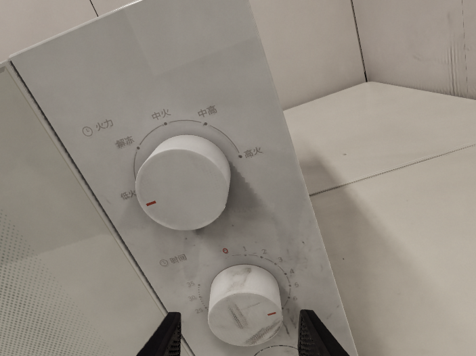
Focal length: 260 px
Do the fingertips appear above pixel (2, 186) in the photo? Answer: no
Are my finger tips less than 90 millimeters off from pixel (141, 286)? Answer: yes
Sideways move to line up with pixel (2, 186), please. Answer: 110 millimeters left
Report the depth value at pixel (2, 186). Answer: 122 millimeters
